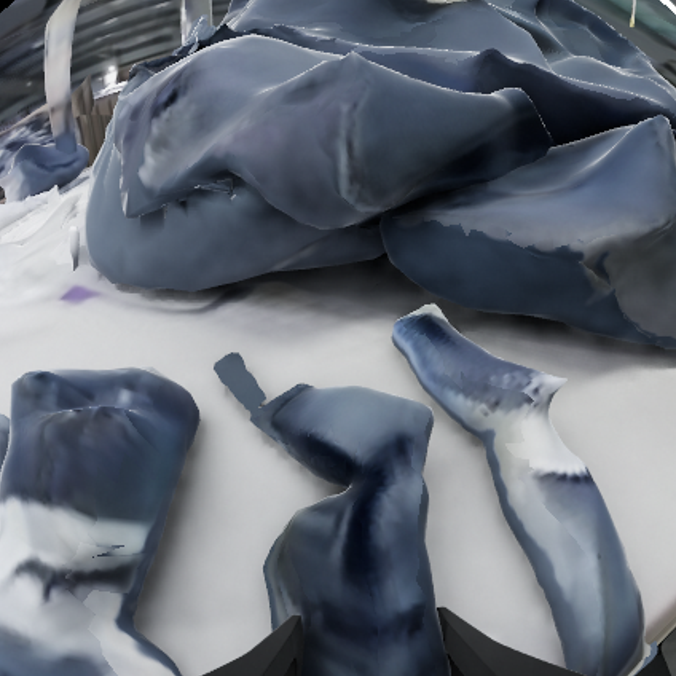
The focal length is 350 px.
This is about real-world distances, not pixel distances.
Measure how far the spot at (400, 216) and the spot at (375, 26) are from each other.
Roughly 327 mm
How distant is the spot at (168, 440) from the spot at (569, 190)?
Roughly 259 mm
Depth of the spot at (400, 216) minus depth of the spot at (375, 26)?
Roughly -108 mm
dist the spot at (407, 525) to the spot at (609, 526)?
Roughly 82 mm
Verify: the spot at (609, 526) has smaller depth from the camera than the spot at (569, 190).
Yes
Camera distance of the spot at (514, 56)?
Roughly 262 mm
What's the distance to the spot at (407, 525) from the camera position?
Roughly 90 mm
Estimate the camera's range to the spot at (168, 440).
Roughly 123 mm
